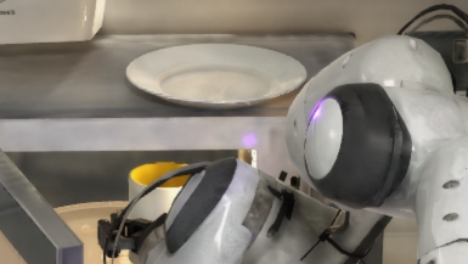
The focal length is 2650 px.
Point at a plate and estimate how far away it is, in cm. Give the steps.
Location: (249, 72)
Endpoints: (126, 76), (306, 76)
Size in pixels = 306 - 126 = 180 px
Real size ≈ 18.8 cm
Depth = focal length × real size / size in pixels = 2650 × 18.8 / 180 = 276.8 cm
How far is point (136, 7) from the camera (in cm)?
296.3
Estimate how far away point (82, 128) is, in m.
2.721
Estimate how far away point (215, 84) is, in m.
2.800
